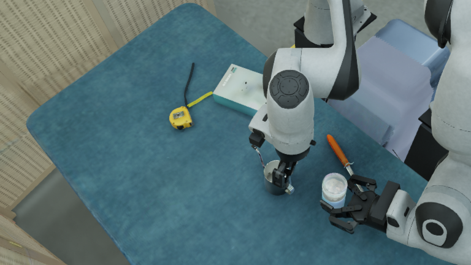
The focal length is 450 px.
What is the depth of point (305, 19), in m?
1.43
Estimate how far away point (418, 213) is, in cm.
86.2
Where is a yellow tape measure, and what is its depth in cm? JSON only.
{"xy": [180, 122], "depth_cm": 131.6}
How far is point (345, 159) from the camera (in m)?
1.21
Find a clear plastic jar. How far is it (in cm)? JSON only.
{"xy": [332, 200], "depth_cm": 102.7}
